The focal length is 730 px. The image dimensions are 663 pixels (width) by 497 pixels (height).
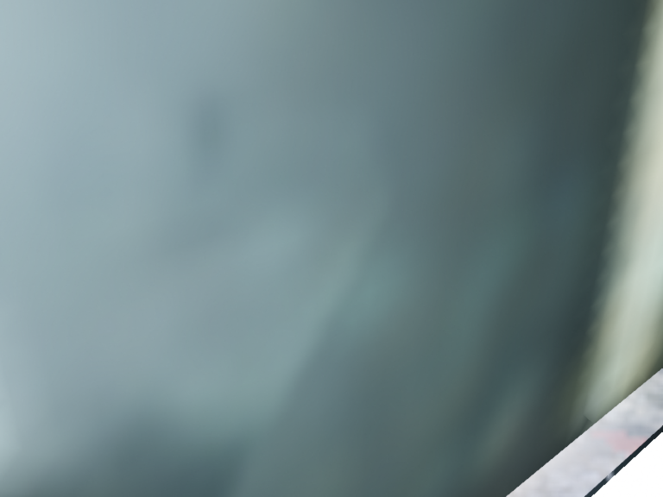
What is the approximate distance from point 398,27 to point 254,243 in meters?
0.492

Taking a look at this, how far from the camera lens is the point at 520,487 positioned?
2.494 metres

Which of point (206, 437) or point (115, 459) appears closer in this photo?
point (115, 459)

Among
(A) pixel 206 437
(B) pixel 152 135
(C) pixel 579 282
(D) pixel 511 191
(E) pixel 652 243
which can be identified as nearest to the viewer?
(B) pixel 152 135

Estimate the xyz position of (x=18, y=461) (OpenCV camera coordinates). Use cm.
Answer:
(-49.4, 33.6, 115.0)

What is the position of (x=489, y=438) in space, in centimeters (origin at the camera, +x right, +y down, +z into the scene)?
(48.4, 58.2, 222.6)

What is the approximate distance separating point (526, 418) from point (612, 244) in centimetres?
62.5

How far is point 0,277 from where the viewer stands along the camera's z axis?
102.8 cm

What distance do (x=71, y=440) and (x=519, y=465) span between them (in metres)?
1.679

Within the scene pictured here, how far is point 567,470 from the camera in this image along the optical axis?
256.0cm

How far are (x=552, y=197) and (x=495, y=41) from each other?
1.828 ft

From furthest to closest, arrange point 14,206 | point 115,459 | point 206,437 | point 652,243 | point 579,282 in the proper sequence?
point 652,243, point 579,282, point 206,437, point 115,459, point 14,206

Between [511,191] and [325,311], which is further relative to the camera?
[511,191]

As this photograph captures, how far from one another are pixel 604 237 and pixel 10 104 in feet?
6.055

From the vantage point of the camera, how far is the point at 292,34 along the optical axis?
1220 millimetres

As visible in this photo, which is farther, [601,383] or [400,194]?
[601,383]

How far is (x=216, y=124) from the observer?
118.1 cm

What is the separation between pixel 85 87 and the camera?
1016 mm

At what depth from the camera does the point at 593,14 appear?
1.807 meters

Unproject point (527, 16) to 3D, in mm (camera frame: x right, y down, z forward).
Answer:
(440, -520, 1634)

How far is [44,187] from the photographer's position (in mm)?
1026

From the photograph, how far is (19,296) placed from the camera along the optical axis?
3.468 ft

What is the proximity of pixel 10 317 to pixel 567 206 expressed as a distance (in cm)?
152.3
